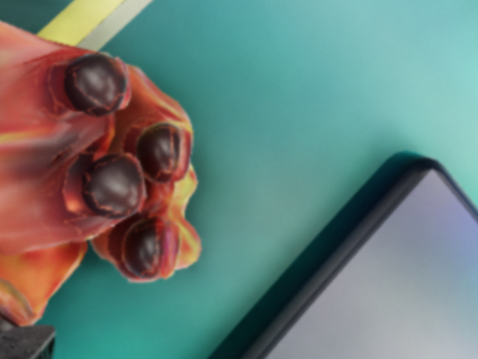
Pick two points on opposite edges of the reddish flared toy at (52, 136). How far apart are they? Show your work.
Actual size ≈ 6.3 cm
Edge pixels: (38, 36), (67, 242)
Apparent size = √((67 − 38)² + (242 − 36)²) = 208 px
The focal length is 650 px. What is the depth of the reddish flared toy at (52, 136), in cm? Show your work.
Distance = focal length × actual size / apparent size = 650 × 6.3 / 208 = 19.7 cm
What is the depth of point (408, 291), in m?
0.29
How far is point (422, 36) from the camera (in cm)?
30.1
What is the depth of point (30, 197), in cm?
19.3
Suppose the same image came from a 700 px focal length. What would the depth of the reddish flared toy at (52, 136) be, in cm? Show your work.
Distance = focal length × actual size / apparent size = 700 × 6.3 / 208 = 21.2 cm
